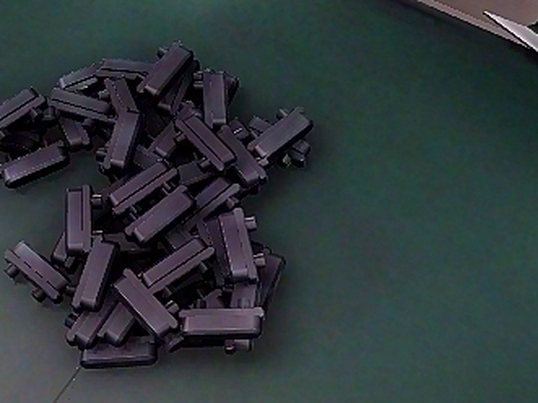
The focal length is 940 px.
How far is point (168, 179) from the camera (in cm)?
16.4
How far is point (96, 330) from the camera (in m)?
0.154
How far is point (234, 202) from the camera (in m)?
0.165
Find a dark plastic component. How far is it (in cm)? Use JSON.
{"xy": [234, 317], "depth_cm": 14.9}
